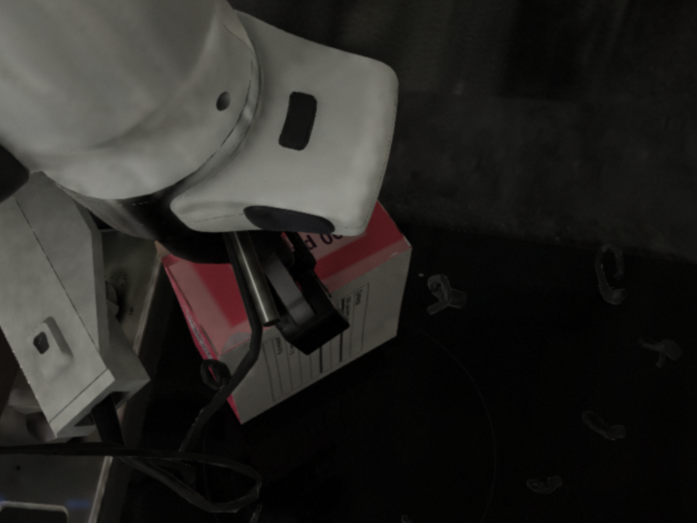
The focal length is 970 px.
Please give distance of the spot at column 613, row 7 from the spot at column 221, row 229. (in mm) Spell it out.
five hundred ninety millimetres
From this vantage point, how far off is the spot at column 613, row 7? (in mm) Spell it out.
eight hundred thirty-nine millimetres
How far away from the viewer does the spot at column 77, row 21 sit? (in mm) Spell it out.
two hundred forty-two millimetres
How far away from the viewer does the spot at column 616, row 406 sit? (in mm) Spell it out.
six hundred ninety-one millimetres
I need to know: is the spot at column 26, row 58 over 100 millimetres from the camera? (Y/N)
Y
